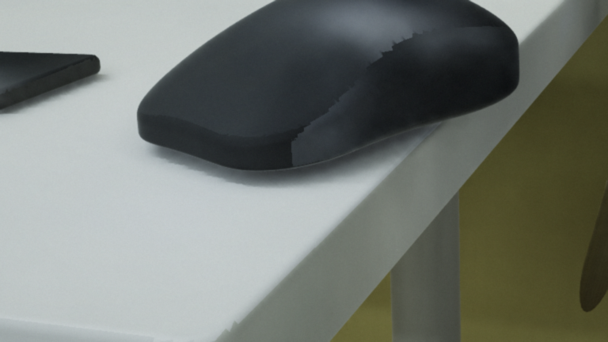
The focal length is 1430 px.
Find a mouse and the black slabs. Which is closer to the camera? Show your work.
Mouse: at (315, 70), depth ~ 34.3 cm
Black slabs: at (28, 70), depth ~ 43.0 cm
Depths: 34.3 < 43.0
Answer: mouse
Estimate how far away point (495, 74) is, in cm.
37.2
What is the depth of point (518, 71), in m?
0.38
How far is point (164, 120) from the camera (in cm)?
35.3
